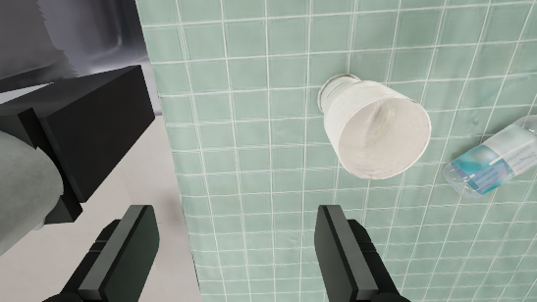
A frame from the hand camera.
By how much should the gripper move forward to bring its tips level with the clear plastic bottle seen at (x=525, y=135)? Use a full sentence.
The remaining forward travel before the fingers are even with the clear plastic bottle seen at (x=525, y=135) is 22.4 cm.

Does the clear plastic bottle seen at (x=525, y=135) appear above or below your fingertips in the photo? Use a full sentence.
The clear plastic bottle seen at (x=525, y=135) appears above the fingertips in the photo.

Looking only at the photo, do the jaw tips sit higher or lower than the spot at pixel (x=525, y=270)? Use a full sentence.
In the photo, the jaw tips appear higher than the spot at pixel (x=525, y=270).

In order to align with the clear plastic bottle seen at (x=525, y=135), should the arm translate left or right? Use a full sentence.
Measured against the claw, the clear plastic bottle seen at (x=525, y=135) lies right.

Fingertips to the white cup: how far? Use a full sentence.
The white cup lies roughly 24.6 cm from the fingertips.

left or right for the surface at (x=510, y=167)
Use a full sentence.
With respect to the fingers, the surface at (x=510, y=167) is located on the right.

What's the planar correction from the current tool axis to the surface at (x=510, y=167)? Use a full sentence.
In the end effector's frame, pointing the fingers straight at the surface at (x=510, y=167) calls for a shift of 31.9 cm to the right and 9.9 cm down.

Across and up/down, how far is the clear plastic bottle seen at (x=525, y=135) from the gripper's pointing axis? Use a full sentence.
To center the clear plastic bottle seen at (x=525, y=135) on the tool axis, the gripper moves 33.2 cm to the right and 6.3 cm down.

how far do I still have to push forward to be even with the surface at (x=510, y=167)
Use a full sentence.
The approach depth from the fingertips to the surface at (x=510, y=167) is about 21.1 cm.

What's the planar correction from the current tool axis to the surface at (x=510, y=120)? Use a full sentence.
To center the surface at (x=510, y=120) on the tool axis, the gripper moves 34.5 cm to the right and 5.9 cm down.

